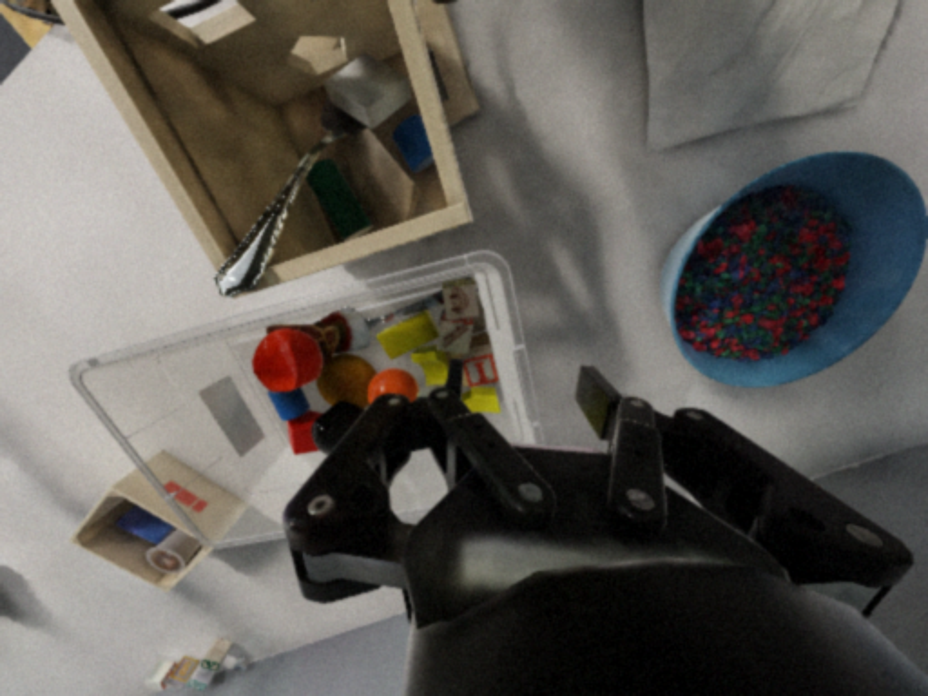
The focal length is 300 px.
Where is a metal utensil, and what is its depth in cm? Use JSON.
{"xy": [241, 269], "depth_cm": 15.4}
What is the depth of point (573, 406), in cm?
34.6
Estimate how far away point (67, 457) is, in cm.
39.7
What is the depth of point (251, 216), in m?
0.184
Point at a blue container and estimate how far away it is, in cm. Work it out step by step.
Location: (836, 318)
Edge pixels: (739, 190), (857, 347)
Span in the image = √((857 - 739)² + (347 - 190)²) = 196 px
Physical span ≈ 16.5 cm
Distance = focal length × physical span / span in the image = 300 × 16.5 / 196 = 25.3 cm
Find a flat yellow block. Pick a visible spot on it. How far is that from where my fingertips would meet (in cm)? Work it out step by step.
Where the fingertips would meet: at (519, 375), depth ≈ 17.0 cm
Flat yellow block: at (415, 325), depth ≈ 29.6 cm
Forward = object depth - fingertip depth = 29.6 - 17.0 = 12.6 cm
Right of the fingertips ≈ -7.9 cm
Down from the fingertips ≈ -3.8 cm
Straight-line distance = √(forward² + right² + down²) = √(12.6² + (-7.9)² + (-3.8)²) = 15.3 cm
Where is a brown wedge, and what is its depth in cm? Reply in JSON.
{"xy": [374, 164], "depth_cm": 22.3}
